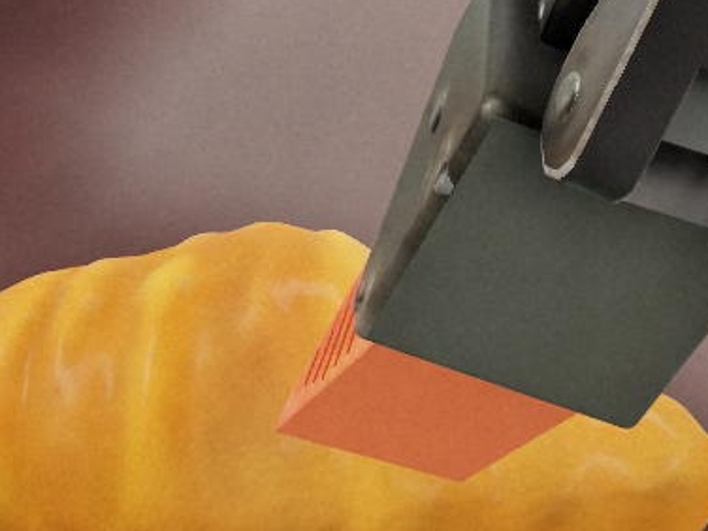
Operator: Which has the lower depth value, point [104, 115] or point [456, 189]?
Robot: point [456, 189]
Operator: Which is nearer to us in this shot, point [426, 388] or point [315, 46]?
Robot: point [426, 388]
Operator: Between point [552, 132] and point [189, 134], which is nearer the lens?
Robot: point [552, 132]
